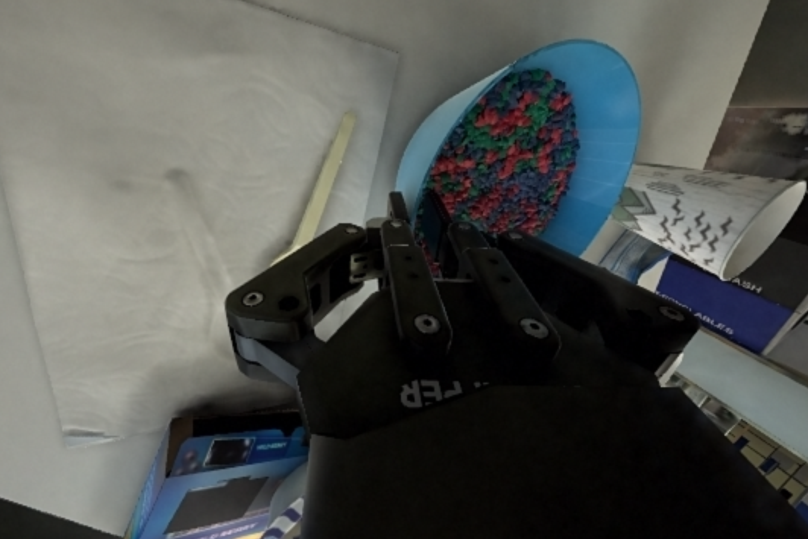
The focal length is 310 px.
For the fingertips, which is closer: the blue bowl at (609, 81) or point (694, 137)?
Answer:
blue bowl at (609, 81)
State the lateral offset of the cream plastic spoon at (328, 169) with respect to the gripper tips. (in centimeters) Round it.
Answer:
5 left
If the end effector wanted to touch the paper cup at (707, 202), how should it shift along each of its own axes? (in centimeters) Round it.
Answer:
25 right / 3 down / 7 forward
